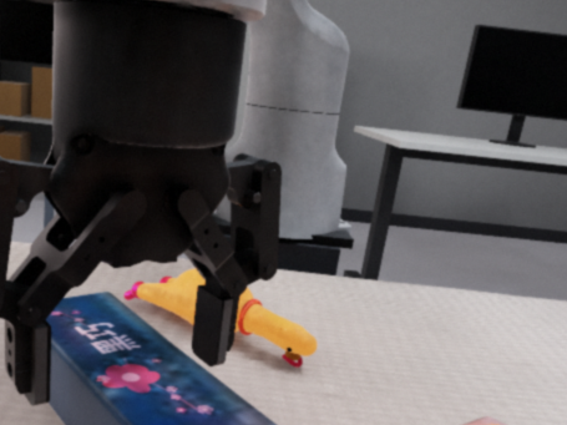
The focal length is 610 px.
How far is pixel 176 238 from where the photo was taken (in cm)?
26.5

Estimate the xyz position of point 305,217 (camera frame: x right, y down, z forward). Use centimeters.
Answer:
(2.3, 0.7, 71.1)

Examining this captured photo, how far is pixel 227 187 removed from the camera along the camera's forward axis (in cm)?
27.7

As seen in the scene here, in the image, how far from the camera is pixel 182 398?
24.4cm

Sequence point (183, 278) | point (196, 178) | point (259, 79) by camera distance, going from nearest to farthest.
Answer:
point (196, 178) → point (183, 278) → point (259, 79)

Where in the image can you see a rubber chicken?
[298,339]

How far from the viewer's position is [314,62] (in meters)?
0.683

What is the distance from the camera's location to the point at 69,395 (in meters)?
0.265

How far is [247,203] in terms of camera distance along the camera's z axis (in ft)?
0.967

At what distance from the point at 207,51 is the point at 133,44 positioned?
26 millimetres

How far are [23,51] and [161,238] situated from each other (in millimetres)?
103

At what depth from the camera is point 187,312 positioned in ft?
1.316

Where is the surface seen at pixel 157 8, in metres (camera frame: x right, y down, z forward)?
(-0.043, -0.068, 0.210)

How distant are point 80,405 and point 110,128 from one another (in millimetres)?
125

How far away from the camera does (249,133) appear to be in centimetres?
71.5

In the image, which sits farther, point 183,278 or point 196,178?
point 183,278

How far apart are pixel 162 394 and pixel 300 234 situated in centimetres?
47.0
